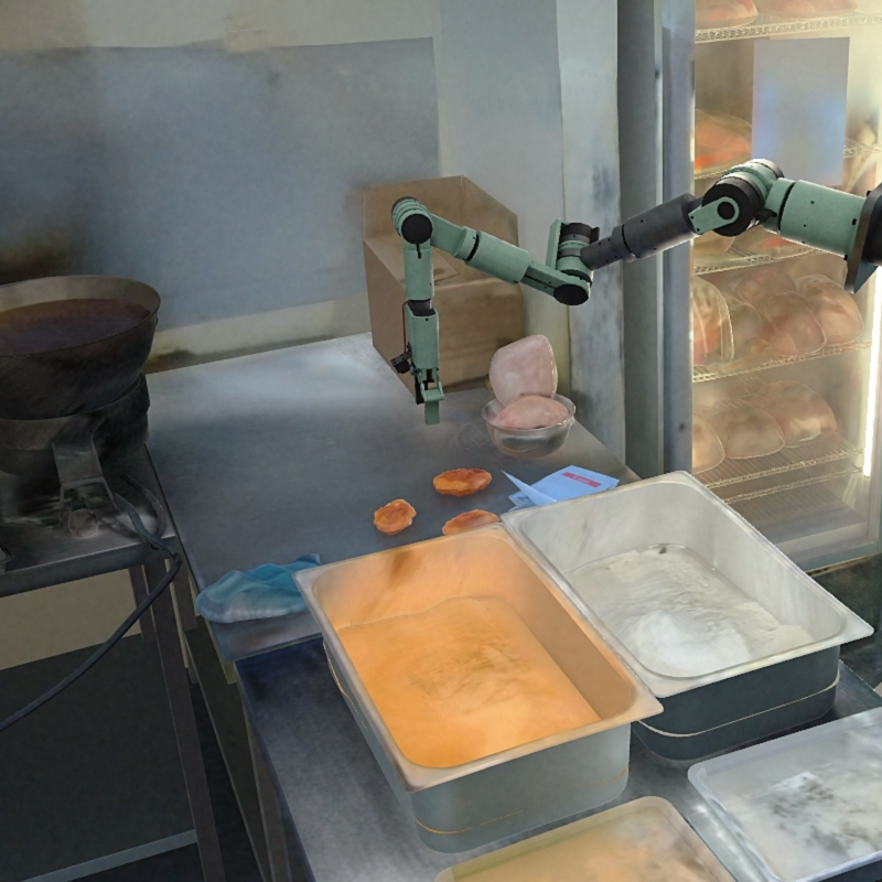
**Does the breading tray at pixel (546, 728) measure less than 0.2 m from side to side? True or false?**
false

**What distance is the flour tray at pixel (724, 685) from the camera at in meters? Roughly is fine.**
1.7

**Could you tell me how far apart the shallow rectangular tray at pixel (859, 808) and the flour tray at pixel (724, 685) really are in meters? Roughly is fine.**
0.2

